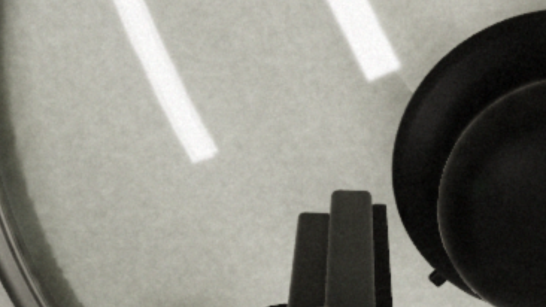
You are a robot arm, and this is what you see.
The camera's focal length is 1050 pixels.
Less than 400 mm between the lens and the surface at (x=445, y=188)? Yes.
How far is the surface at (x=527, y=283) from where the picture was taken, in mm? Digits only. 172
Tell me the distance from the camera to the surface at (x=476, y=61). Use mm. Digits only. 181
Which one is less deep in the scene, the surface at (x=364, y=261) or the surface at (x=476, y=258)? surface at (x=364, y=261)
